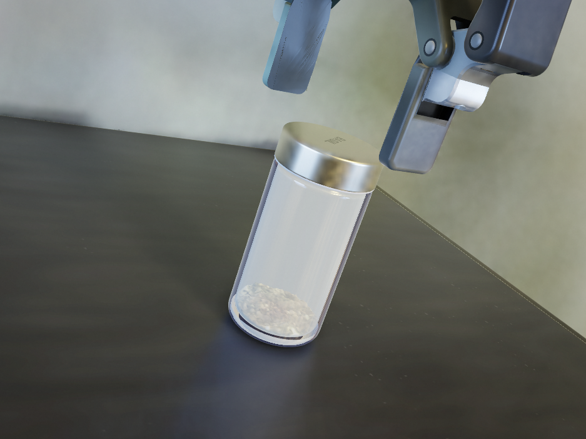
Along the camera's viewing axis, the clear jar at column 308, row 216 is 0.280 m out.
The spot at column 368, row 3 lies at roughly 0.567 m from the camera.
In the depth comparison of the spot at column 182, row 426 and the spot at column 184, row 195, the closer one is the spot at column 182, row 426.
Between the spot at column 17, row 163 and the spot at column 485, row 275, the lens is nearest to the spot at column 17, row 163.
